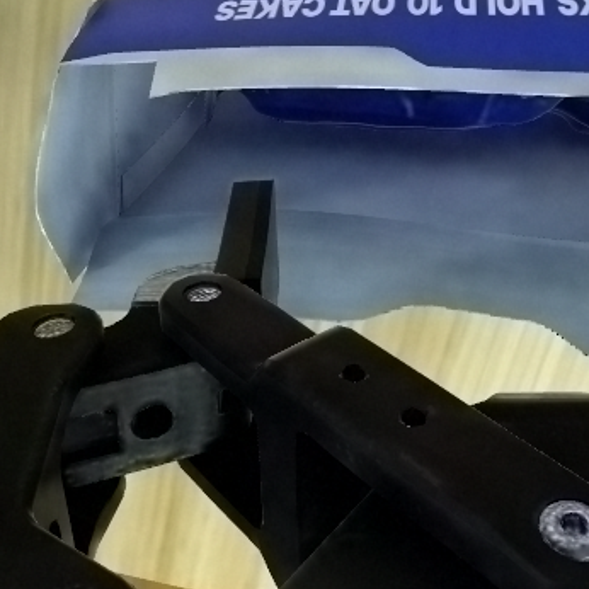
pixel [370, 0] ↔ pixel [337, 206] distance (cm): 6.1
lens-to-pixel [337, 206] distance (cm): 21.8
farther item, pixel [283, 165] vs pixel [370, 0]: pixel [283, 165]
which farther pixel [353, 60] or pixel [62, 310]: pixel [353, 60]
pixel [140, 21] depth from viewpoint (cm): 17.5
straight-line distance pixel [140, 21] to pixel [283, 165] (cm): 8.4
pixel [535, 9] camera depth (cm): 16.4
